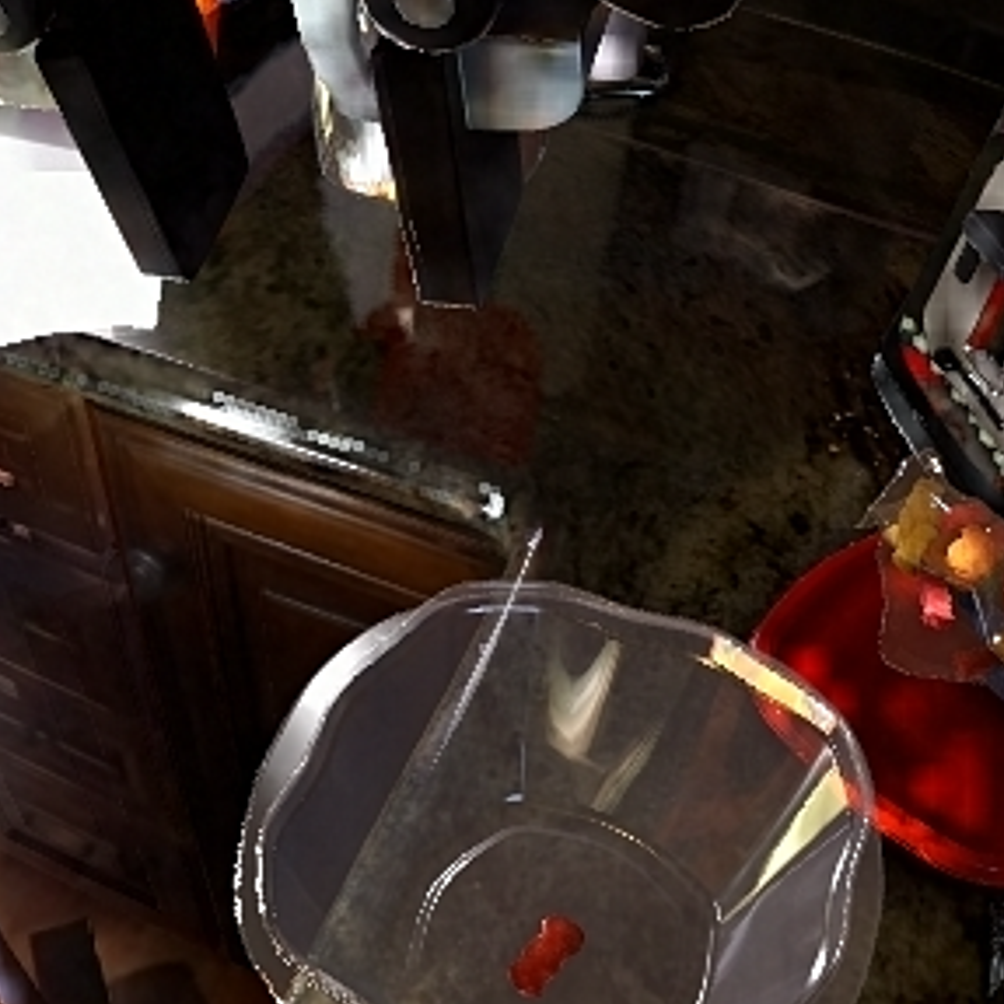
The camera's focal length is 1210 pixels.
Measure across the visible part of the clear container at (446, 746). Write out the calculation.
Real size ≈ 17.8 cm
Opposite edges: (259, 773), (874, 944)
Apparent size = √((874 - 259)² + (944 - 773)²) = 638 px
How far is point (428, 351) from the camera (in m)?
0.579
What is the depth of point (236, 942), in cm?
112.1
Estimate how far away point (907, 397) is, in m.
0.562
